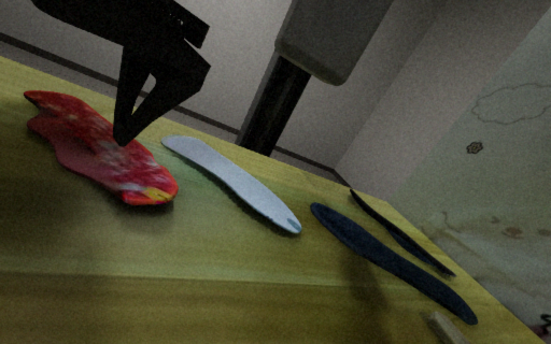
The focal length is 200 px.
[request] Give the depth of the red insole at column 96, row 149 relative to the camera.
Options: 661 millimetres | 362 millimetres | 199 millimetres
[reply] 199 millimetres
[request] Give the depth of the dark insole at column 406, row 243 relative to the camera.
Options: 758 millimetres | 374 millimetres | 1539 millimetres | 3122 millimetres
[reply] 374 millimetres
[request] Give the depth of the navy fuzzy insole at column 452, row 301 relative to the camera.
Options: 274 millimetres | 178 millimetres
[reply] 274 millimetres
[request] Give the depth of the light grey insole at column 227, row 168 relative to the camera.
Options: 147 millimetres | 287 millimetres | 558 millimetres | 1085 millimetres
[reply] 287 millimetres
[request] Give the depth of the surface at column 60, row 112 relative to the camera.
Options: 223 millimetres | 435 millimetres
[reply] 223 millimetres
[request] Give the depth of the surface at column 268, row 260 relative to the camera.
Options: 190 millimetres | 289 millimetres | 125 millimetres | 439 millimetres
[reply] 190 millimetres
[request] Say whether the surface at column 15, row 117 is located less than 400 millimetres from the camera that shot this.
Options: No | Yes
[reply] Yes
